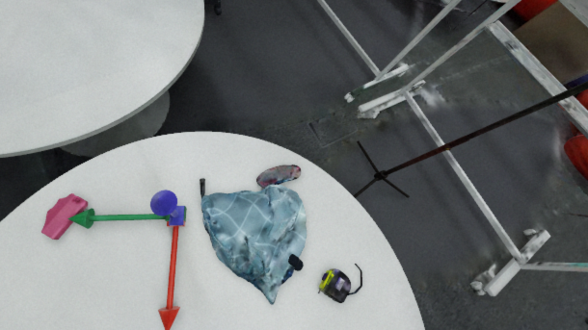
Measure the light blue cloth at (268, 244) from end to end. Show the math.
Physical size ≈ 24.8 cm
Opposite edges: (215, 252), (305, 239)
Size in the image = √((305 - 215)² + (252 - 239)²) = 91 px
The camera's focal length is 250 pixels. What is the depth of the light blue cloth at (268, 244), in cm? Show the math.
Distance from the camera = focal length · physical size / size in the image = 250 · 24.8 / 91 = 68.1 cm
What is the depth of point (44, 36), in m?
0.820
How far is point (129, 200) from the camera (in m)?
0.674
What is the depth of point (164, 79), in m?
0.837
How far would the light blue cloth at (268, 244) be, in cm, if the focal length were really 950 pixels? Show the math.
Distance from the camera = focal length · physical size / size in the image = 950 · 24.8 / 91 = 258.9 cm
